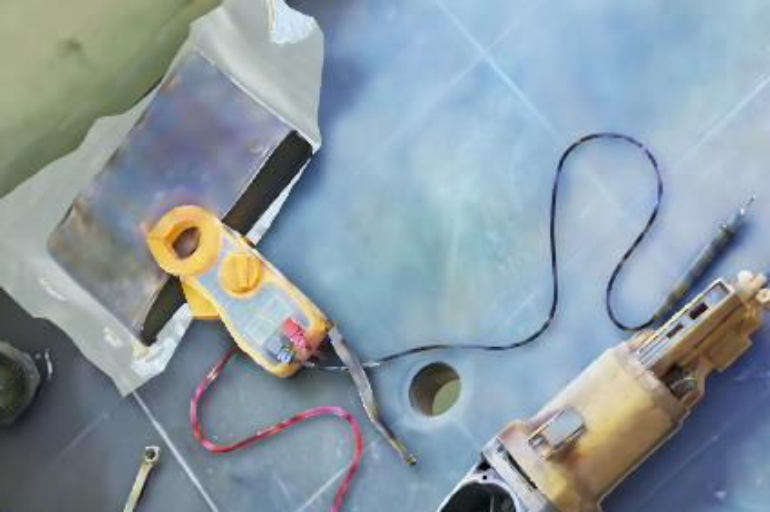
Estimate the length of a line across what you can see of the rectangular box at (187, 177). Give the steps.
Real size ≈ 19.4 cm
Endpoints: (90, 297), (253, 98)
Size in the image = √((253 − 90)² + (297 − 98)²) = 257 px
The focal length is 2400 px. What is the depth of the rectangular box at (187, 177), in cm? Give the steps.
Depth = focal length × real size / size in the image = 2400 × 19.4 / 257 = 181.2 cm
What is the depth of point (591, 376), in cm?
157.5
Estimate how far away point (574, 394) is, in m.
1.574
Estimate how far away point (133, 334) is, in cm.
179.4
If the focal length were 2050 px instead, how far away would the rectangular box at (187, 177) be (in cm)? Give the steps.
Depth = focal length × real size / size in the image = 2050 × 19.4 / 257 = 154.7 cm
